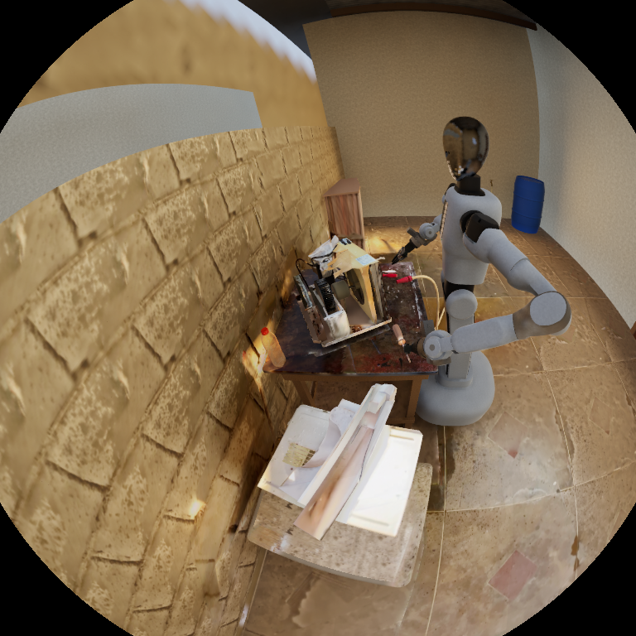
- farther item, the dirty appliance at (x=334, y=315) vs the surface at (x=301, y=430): The dirty appliance at (x=334, y=315)
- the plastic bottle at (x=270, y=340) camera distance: 103.0 cm
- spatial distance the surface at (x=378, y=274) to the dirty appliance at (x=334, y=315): 25.3 cm
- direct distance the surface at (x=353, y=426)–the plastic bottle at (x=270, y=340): 50.7 cm
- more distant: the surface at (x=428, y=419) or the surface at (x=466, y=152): The surface at (x=428, y=419)
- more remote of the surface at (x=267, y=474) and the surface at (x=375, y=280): The surface at (x=375, y=280)
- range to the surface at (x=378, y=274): 101.5 cm
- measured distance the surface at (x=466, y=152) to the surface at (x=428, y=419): 141.4 cm
